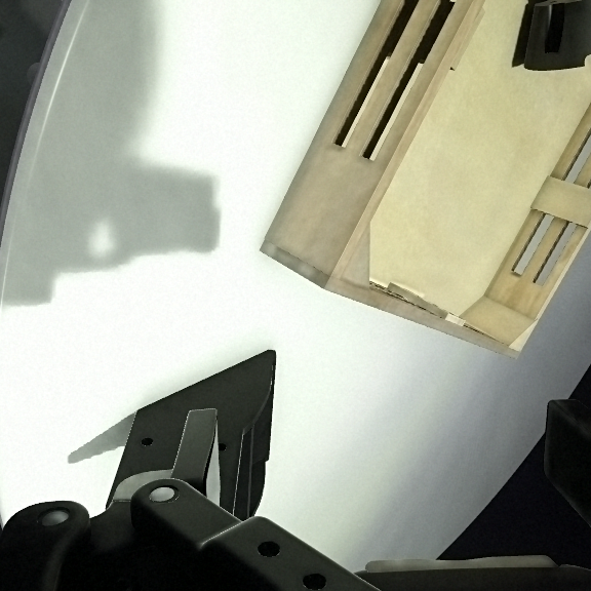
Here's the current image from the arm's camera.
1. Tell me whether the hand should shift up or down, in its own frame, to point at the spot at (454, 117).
up
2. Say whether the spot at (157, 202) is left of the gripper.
yes
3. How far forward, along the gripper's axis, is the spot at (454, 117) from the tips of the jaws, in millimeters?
approx. 252 mm
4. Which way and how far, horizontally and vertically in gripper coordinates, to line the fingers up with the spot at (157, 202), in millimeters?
left 78 mm, then up 49 mm
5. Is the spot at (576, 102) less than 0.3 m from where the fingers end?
no
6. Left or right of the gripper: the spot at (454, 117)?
right
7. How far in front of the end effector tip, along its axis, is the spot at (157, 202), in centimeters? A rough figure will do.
approx. 12 cm
